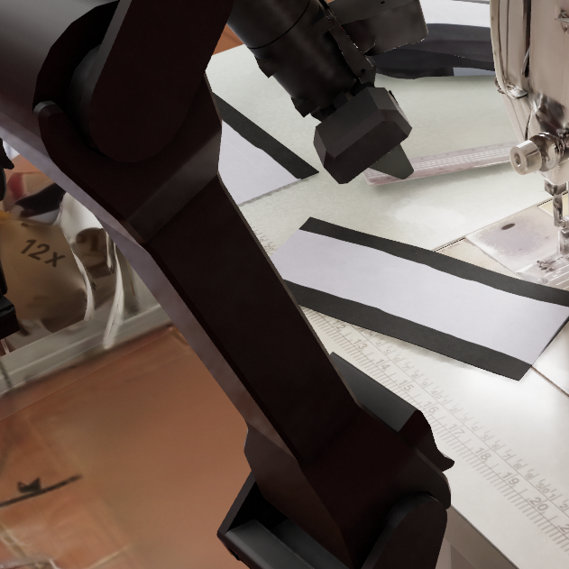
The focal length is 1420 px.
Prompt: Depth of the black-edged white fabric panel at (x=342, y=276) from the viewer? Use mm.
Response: 959 millimetres

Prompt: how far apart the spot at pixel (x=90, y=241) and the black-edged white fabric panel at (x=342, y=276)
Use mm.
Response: 1122 millimetres

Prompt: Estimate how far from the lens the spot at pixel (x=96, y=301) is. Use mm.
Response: 2112 millimetres

